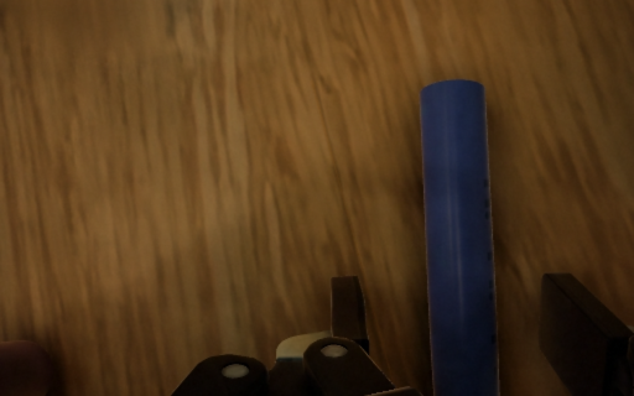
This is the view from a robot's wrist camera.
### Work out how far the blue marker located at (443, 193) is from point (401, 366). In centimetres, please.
Roughly 5.0cm in a straight line.

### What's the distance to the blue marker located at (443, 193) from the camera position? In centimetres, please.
17.1cm from the camera.

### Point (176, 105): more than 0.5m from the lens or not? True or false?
false

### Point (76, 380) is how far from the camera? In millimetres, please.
Point (76, 380) sits about 179mm away.

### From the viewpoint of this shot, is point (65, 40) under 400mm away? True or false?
true

